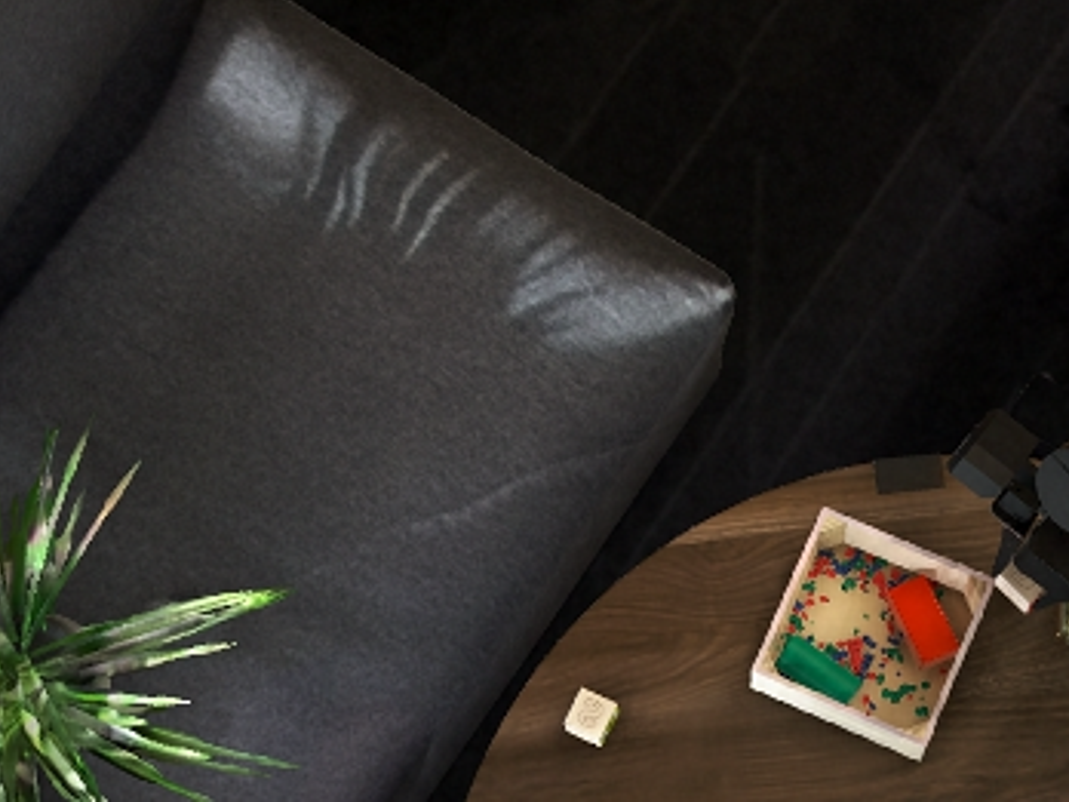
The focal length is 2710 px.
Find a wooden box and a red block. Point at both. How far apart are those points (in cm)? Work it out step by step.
Wooden box: at (846, 609), depth ≈ 198.6 cm
Red block: at (941, 646), depth ≈ 194.2 cm
Gap across the image ≈ 6.6 cm
Depth gap = 198.6 − 194.2 = 4.4 cm
Total distance = √(gap across the image² + depth gap²) = √(6.6² + 4.4²) = 7.9 cm
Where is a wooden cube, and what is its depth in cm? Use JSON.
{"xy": [588, 720], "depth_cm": 195.5}
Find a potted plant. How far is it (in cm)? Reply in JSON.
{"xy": [29, 686], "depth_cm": 246.1}
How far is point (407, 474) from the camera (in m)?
2.706
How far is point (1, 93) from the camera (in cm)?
264.3
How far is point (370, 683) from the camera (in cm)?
265.2
